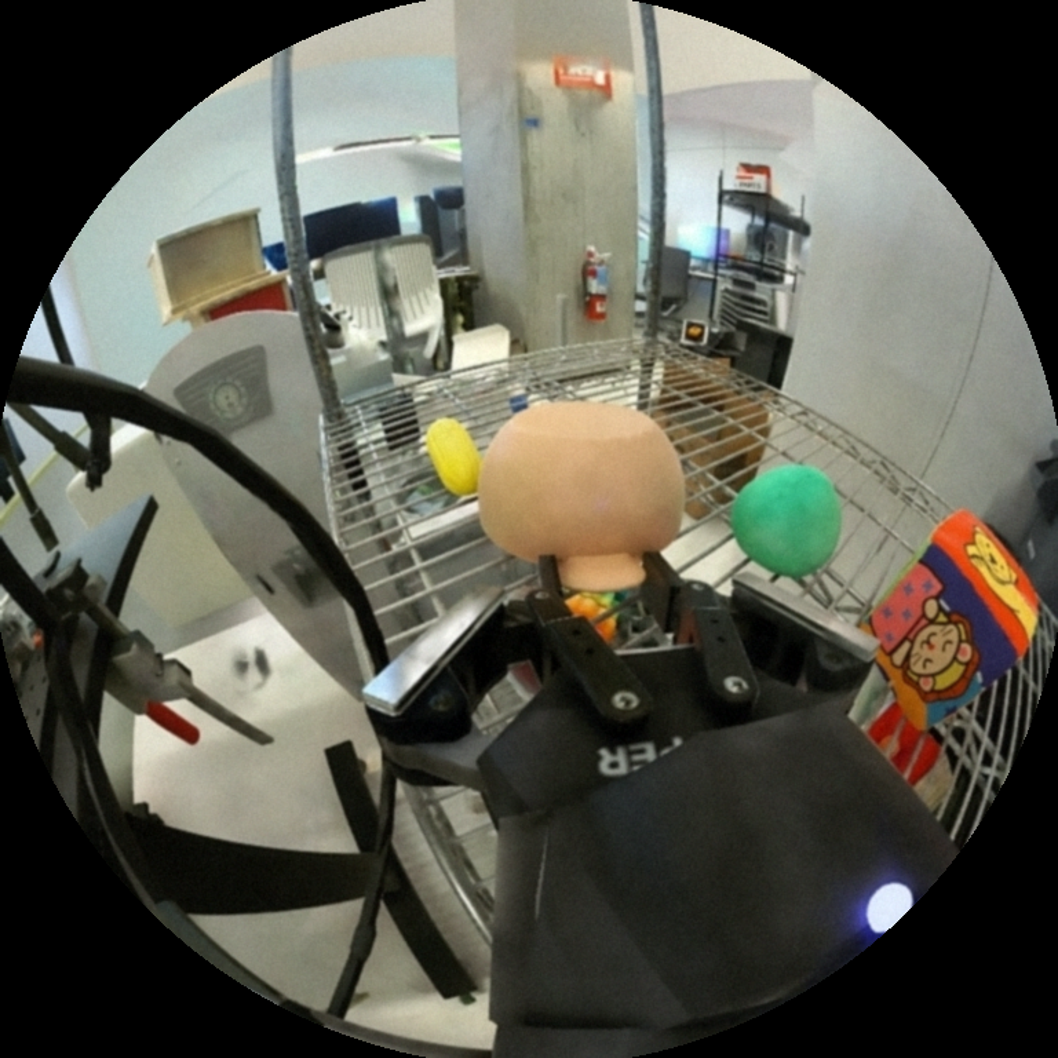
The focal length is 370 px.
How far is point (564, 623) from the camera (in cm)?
9.6
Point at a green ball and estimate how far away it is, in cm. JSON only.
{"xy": [799, 535], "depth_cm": 15.7}
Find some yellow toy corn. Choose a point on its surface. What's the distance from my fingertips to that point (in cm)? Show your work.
Where the fingertips would meet: pixel (598, 572), depth ≈ 16.8 cm
Yellow toy corn: pixel (462, 464), depth ≈ 22.9 cm
Ahead = object depth − fingertip depth = 22.9 − 16.8 = 6.1 cm
Right of the fingertips ≈ -7.4 cm
Down from the fingertips ≈ -6.0 cm
Distance = √(ahead² + right² + down²) = √(6.1² + (-7.4)² + (-6.0)²) = 11.3 cm
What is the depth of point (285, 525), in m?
0.476
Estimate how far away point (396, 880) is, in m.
0.434
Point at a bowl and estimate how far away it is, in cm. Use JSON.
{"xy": [537, 463], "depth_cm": 16.1}
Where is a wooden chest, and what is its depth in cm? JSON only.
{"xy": [225, 267], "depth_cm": 32.1}
